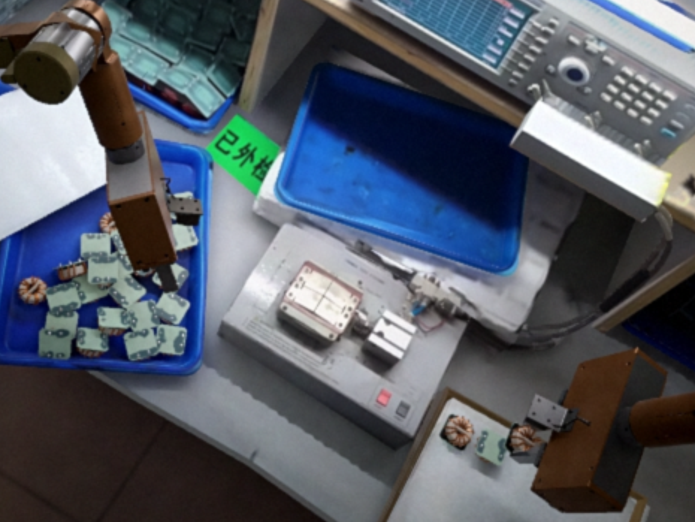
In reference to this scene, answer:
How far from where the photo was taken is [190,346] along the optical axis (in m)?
0.994

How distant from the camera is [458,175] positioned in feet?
3.788

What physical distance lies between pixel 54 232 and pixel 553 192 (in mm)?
706

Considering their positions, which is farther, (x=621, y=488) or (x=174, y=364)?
(x=174, y=364)

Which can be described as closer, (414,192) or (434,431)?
(434,431)

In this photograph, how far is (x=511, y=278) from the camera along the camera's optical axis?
3.641ft

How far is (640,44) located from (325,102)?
46.5 centimetres

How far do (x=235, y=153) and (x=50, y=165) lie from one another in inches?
10.07

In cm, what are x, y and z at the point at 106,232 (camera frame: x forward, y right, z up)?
(102.3, -31.0, 3.7)

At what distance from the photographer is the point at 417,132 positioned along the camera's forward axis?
1169 mm

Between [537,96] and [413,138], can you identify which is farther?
[413,138]

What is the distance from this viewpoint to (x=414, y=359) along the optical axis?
1.014 metres

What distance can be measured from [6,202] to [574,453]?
2.357 feet

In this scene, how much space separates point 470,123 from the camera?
1.189 meters

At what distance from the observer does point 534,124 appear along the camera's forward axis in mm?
862

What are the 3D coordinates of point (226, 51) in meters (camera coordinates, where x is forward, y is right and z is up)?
(1.172, -0.177, 0.306)

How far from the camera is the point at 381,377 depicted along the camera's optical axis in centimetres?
99.0
